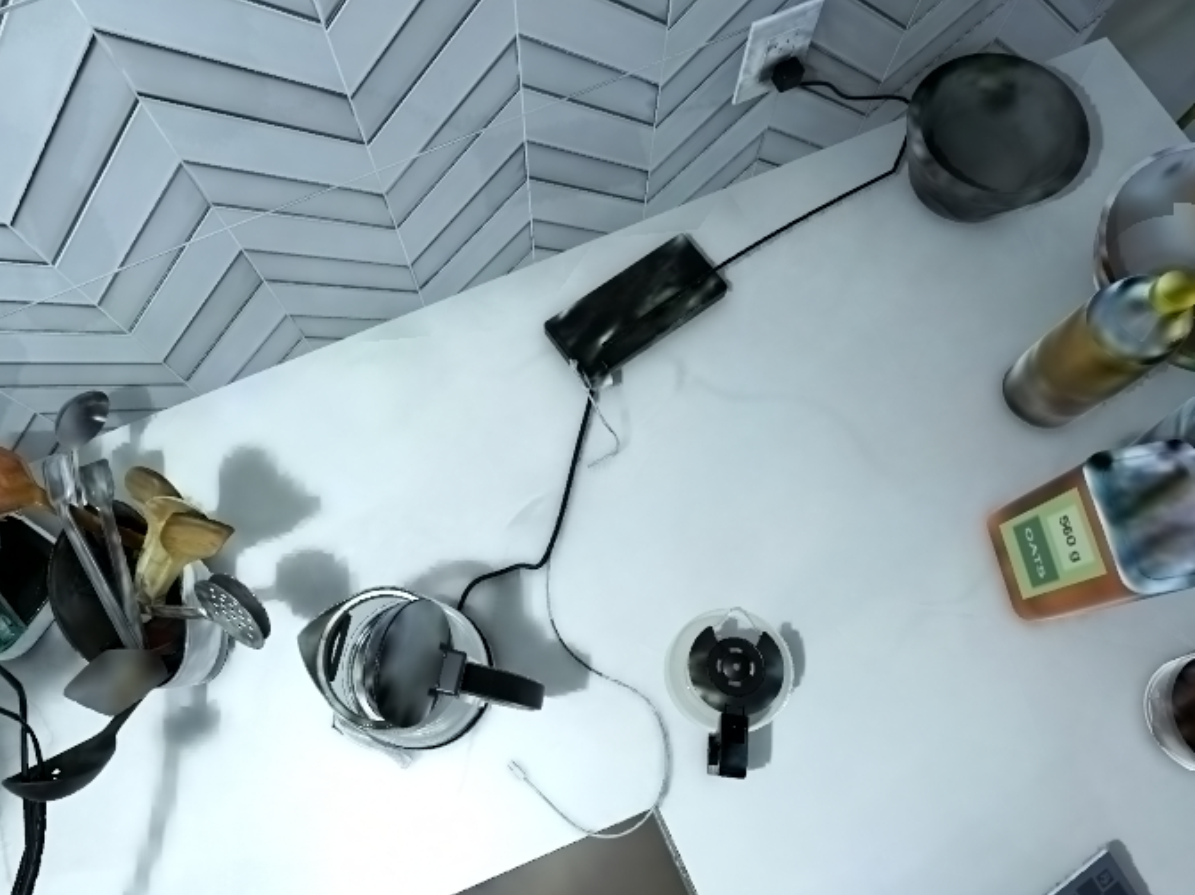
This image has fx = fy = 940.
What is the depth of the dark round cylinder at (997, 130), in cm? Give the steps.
Real size: about 19.9 cm
Edges: (908, 160), (1080, 103)
Size in the image = sqrt((1080 - 908)^2 + (160 - 103)^2) = 181 px
Depth = focal length * real size / size in the image = 940 * 19.9 / 181 = 103.3 cm
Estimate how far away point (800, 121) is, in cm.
111.4
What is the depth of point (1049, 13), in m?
1.11
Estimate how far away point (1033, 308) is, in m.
1.12
